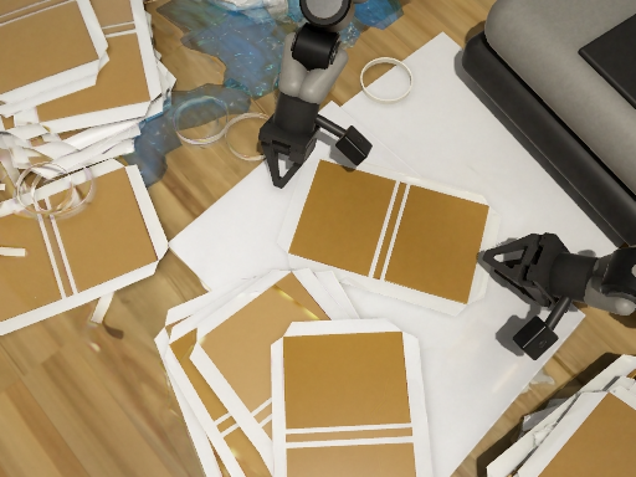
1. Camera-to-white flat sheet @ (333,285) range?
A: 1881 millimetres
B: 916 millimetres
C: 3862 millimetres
B: 916 millimetres
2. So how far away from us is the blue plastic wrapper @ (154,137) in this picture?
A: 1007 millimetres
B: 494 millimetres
A: 1007 millimetres
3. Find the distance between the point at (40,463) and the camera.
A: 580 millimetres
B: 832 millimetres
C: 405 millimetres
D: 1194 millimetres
B: 832 millimetres
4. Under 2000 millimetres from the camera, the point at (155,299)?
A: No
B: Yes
B: Yes
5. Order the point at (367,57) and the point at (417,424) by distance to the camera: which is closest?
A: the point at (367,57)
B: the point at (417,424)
B: the point at (417,424)
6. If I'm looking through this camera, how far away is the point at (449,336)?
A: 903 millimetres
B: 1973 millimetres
A: 903 millimetres
